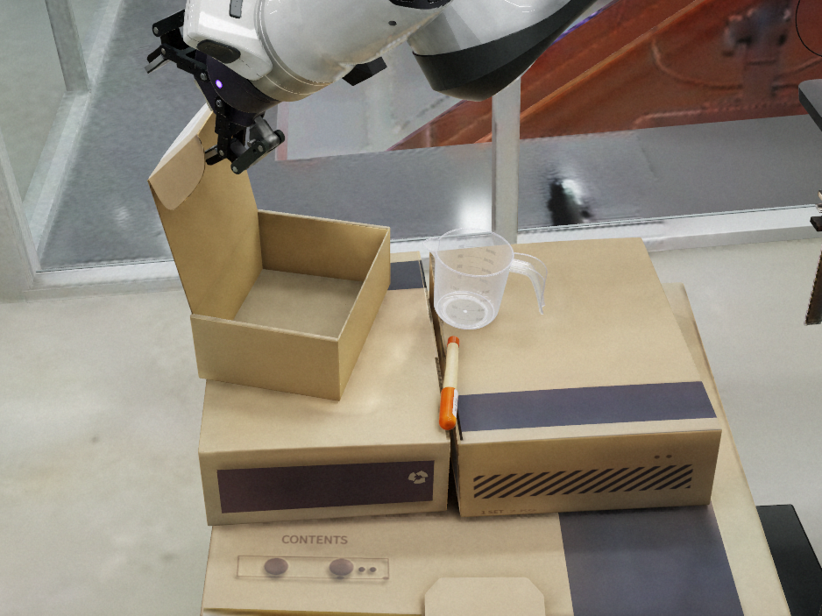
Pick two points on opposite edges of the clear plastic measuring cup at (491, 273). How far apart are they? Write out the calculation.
Actual size ~ 11.4 cm
Edges: (434, 284), (544, 264)
Size in pixels = sqrt((544 - 434)**2 + (284 - 264)**2) = 112 px
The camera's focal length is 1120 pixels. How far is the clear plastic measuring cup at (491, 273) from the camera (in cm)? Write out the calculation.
Depth = focal length * actual size / size in pixels = 1120 * 11.4 / 112 = 114.0 cm
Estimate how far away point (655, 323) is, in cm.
118.0
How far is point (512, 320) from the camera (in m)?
1.208
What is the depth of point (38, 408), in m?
2.288
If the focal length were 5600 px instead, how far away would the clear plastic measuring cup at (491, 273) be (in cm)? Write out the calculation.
Depth = focal length * actual size / size in pixels = 5600 * 11.4 / 112 = 570.0 cm
